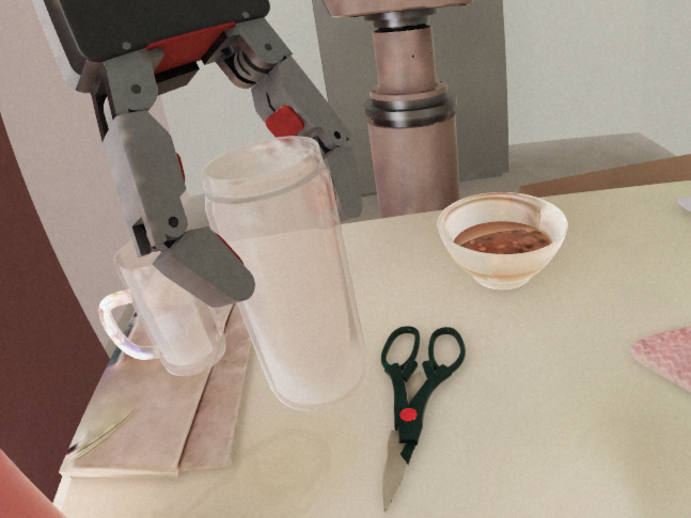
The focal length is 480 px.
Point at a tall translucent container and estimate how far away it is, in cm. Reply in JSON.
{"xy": [278, 224], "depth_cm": 25.2}
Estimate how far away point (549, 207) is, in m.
0.555
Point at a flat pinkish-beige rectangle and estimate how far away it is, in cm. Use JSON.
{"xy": [153, 428], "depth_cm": 40.1}
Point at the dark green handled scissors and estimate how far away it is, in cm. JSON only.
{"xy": [405, 408], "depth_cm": 40.3}
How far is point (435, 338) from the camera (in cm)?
47.8
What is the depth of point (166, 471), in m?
0.359
